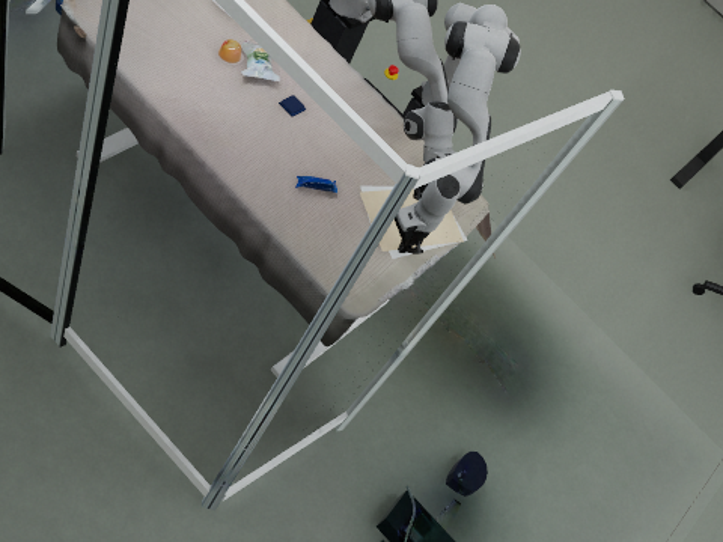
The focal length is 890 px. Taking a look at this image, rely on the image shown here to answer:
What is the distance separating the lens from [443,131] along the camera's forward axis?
268.4 cm

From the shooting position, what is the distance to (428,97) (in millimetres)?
3057

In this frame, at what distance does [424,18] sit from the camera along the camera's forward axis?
2700 mm

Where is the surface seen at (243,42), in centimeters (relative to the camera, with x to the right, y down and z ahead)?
(-38.9, -75.2, 295.0)

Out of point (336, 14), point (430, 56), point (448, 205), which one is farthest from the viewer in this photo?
point (336, 14)

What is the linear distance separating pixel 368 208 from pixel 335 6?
2.803ft

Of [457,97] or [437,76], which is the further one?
[437,76]

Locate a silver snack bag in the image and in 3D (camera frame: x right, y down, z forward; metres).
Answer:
(256, 66), at (-0.336, -0.655, 2.873)

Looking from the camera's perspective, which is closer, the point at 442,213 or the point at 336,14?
the point at 442,213

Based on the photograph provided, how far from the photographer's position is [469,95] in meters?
2.438

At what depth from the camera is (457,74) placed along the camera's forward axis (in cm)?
245.8

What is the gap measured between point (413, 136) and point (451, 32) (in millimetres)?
363

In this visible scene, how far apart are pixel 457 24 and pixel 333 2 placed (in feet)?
2.613

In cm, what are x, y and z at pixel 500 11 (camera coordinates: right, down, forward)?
(40.1, -74.6, 255.8)

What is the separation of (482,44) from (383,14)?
1.348 feet

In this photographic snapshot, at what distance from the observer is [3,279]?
9.438 ft

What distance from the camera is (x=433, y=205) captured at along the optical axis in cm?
244.0

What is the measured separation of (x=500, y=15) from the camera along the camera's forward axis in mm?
2554
